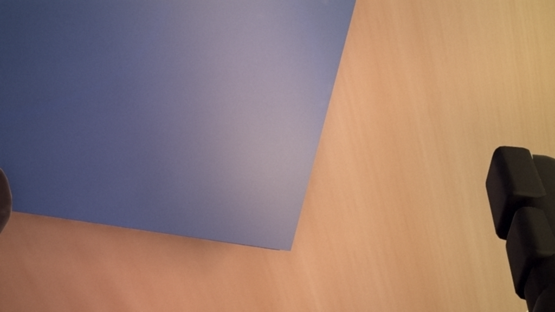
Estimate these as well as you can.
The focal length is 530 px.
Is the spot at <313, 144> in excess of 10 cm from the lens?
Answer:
Yep.
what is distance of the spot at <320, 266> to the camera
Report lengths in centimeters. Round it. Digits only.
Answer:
28
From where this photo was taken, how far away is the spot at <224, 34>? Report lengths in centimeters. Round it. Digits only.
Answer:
19
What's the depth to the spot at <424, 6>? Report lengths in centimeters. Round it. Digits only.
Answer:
30
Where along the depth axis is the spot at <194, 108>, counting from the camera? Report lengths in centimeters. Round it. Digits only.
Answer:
19
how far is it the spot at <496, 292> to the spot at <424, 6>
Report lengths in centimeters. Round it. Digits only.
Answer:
21
